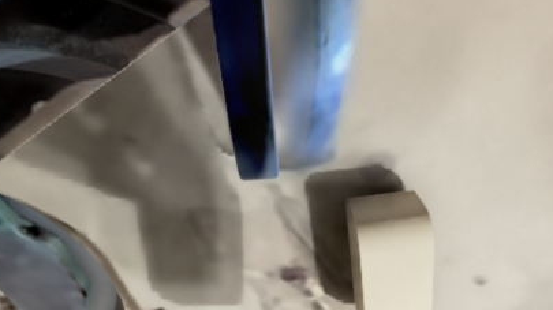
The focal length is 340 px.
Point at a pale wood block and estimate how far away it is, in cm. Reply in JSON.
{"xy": [396, 275], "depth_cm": 11.1}
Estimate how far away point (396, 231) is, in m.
0.11
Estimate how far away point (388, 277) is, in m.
0.11
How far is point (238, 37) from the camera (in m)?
0.08
